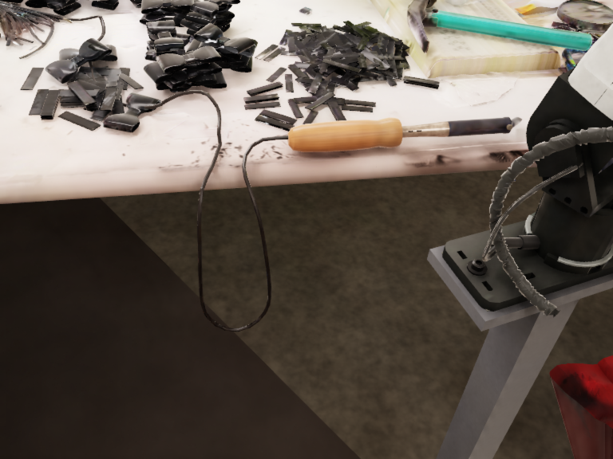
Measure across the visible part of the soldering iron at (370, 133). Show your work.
Actual size ≈ 23.5 cm
Edges: (288, 139), (517, 124)
Size in the image = sqrt((517 - 288)^2 + (139 - 124)^2) = 229 px
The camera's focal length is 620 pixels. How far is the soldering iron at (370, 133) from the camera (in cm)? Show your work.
Distance from the camera = focal length * actual size / size in the image = 620 * 23.5 / 229 = 63.6 cm
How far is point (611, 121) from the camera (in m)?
0.41
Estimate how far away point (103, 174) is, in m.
0.58
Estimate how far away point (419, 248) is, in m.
1.53
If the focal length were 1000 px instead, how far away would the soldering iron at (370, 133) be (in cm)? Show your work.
Distance from the camera = focal length * actual size / size in the image = 1000 * 23.5 / 229 = 102.6 cm
